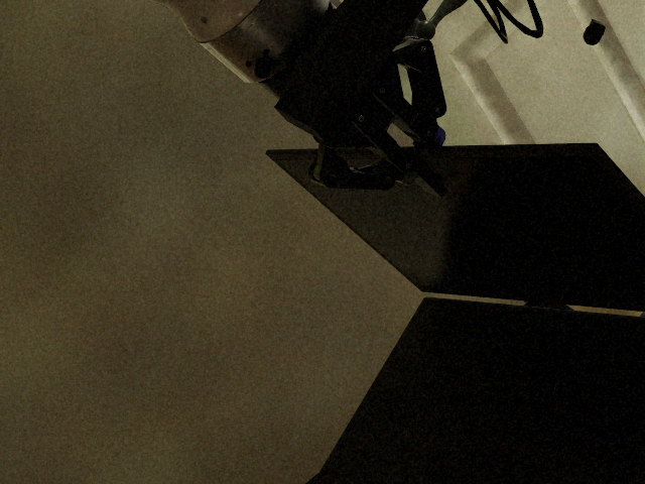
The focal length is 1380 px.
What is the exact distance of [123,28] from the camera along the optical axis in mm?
1876

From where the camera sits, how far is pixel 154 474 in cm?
207.1

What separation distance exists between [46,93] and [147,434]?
21.10 inches

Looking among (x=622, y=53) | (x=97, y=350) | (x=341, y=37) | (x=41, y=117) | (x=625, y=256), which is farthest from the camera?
(x=622, y=53)

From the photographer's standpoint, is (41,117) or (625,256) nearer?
(625,256)

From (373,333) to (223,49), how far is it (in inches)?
52.14

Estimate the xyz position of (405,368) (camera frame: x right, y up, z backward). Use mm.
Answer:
(74, -113, -1228)

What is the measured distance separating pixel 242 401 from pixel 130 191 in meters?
0.390

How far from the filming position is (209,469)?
2.115 m

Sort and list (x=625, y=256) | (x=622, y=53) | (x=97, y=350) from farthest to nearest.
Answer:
(x=622, y=53) > (x=97, y=350) > (x=625, y=256)

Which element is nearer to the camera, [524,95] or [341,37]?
[341,37]

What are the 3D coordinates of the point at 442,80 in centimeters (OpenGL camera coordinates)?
(17.4, 23.3, -198.9)

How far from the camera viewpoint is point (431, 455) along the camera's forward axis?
113.6 cm

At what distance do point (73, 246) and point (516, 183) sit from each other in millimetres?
1047

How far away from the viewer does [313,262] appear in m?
2.115

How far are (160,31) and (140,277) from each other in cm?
35.2

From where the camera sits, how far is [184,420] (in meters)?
2.073

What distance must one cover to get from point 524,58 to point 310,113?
123.4 centimetres

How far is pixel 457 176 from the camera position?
102.7cm

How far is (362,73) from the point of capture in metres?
0.873

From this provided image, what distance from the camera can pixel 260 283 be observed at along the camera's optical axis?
2078 millimetres

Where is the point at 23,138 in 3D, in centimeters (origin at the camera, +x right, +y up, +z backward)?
(-40.0, 13.8, -184.6)

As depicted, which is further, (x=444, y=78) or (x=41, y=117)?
(x=444, y=78)
